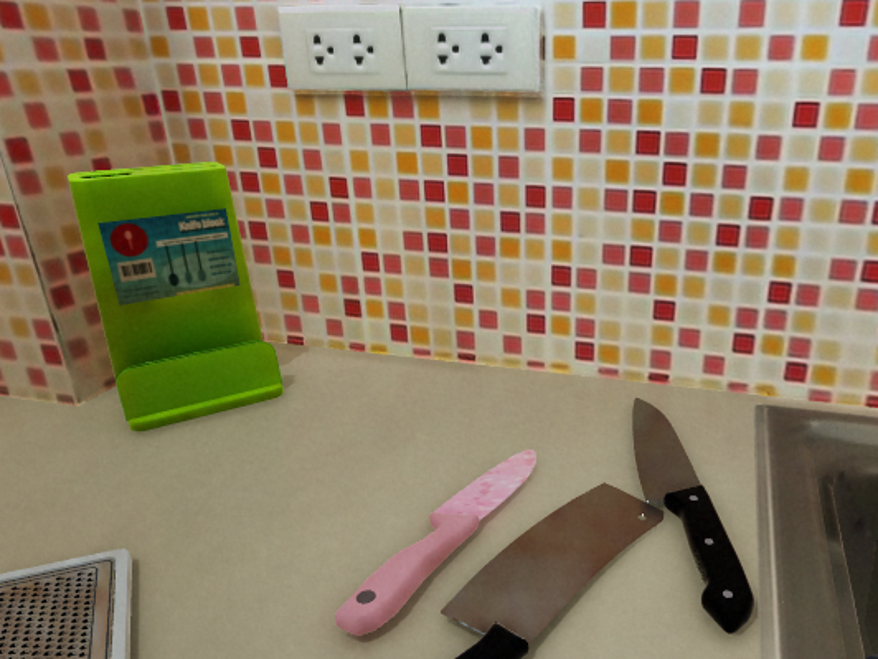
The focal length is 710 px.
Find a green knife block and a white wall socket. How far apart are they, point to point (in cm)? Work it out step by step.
Green knife block: pixel (162, 220), depth ≈ 61.2 cm
White wall socket: pixel (502, 45), depth ≈ 59.8 cm
Difference in the image plane ≈ 32.7 cm
Depth difference = 61.2 - 59.8 = 1.4 cm
Straight-line distance = √(difference in the image plane² + depth difference²) = √(32.7² + 1.4²) = 32.7 cm
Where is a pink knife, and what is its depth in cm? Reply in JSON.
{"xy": [500, 483], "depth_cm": 53.4}
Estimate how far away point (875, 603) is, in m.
0.63
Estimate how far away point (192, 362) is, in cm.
63.6
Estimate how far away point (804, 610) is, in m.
0.42
